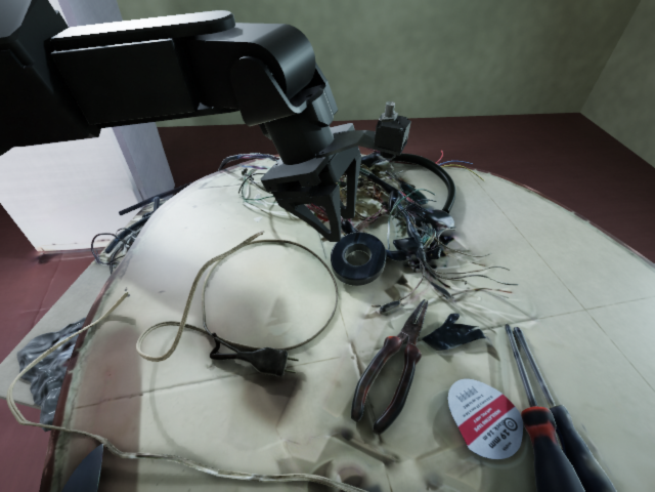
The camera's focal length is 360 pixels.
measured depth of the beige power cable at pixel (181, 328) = 33 cm
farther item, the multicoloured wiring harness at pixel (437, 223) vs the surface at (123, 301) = the multicoloured wiring harness at pixel (437, 223)
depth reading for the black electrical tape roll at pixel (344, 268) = 46 cm
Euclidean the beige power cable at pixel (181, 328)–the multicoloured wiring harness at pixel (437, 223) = 36 cm
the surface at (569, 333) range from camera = 42 cm
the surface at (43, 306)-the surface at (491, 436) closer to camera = the surface at (491, 436)
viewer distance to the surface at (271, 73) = 30 cm
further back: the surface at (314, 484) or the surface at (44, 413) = the surface at (44, 413)
